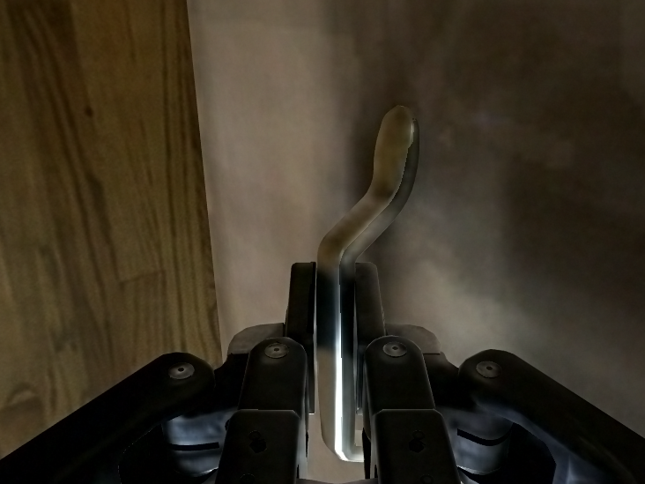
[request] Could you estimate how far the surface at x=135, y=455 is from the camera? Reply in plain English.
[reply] The depth is 0.121 m.
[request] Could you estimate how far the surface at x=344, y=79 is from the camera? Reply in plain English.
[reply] The depth is 0.169 m.
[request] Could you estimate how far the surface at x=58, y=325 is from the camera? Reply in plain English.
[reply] The depth is 0.743 m.
